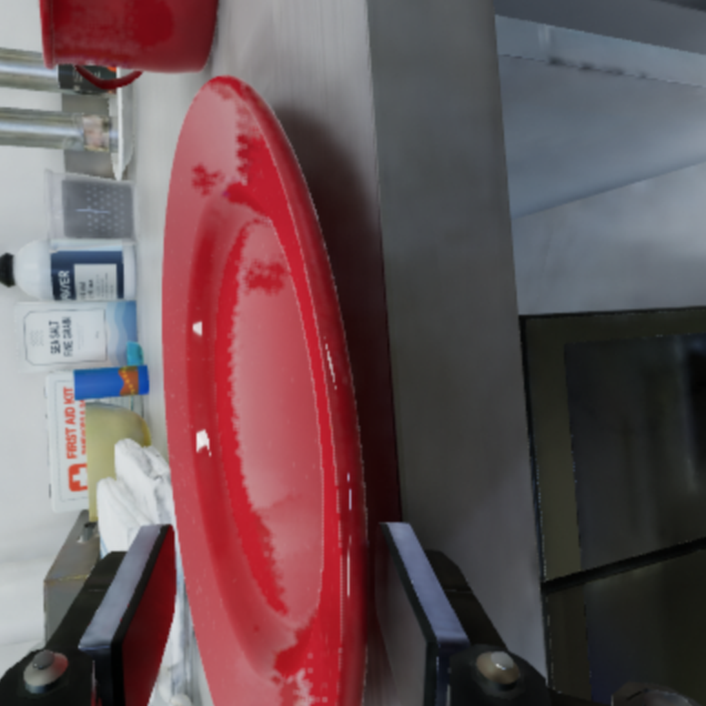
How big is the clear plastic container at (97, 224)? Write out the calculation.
Actual span: about 11.3 cm
Edges: (45, 210), (139, 210)
Span in the image = 139 - 45 = 94 px
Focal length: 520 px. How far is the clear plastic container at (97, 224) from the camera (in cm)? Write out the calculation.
Depth = focal length * actual span / span in the image = 520 * 11.3 / 94 = 62.5 cm
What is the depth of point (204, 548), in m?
0.276
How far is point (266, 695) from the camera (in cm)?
18.1
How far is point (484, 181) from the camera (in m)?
0.137
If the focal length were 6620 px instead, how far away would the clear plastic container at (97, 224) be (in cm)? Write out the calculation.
Depth = focal length * actual span / span in the image = 6620 * 11.3 / 94 = 795.8 cm
